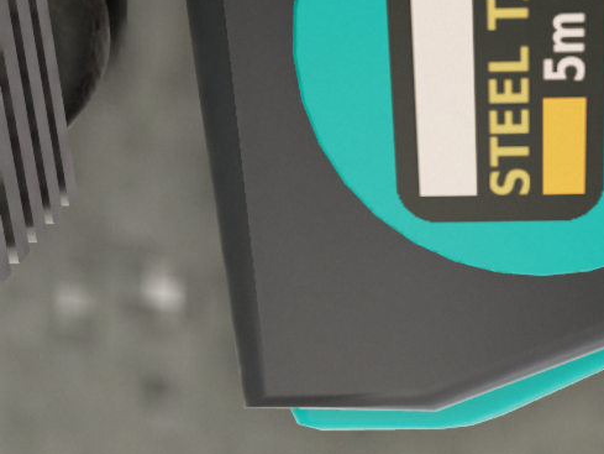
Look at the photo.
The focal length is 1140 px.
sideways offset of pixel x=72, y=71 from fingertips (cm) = left by 5.4
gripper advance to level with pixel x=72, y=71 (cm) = 1.7
